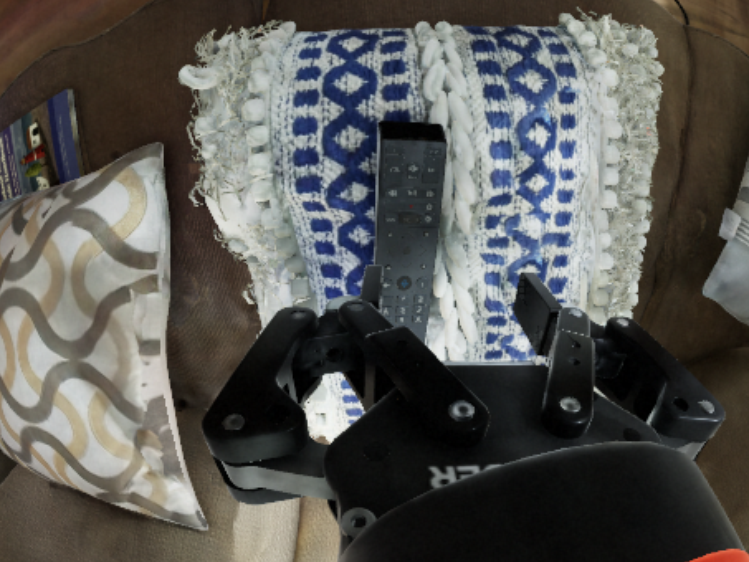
to reach pixel (x=106, y=316) do the jaws go right? (Y/N)
=> N
What's the lateral misalignment of pixel (x=604, y=233) relative to the jaws? Answer in millimeters.
=> right 156 mm
How much should the claw move across and up or down to aim at pixel (x=73, y=362)? Answer in millimeters.
=> left 361 mm, down 121 mm
what's the forward distance to pixel (x=106, y=316) from the fingertips along the approach axis
Answer in millimeters.
=> around 100 mm
Where along the depth axis is pixel (x=604, y=233), counting from the camera? Answer in millimeters.
=> around 272 mm
